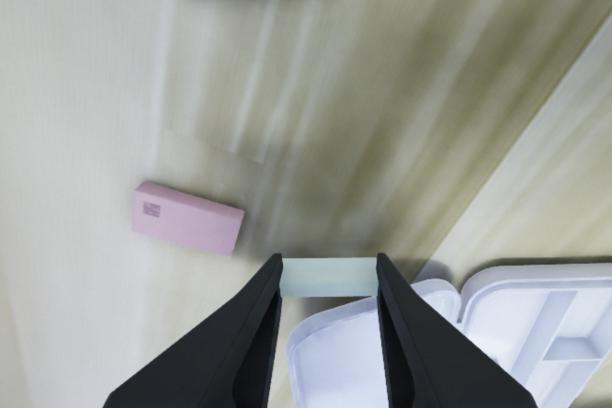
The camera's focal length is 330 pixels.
The gripper tips — how far from the pink eraser located at column 177, row 215? Measure in inches.
=> around 2.7 inches
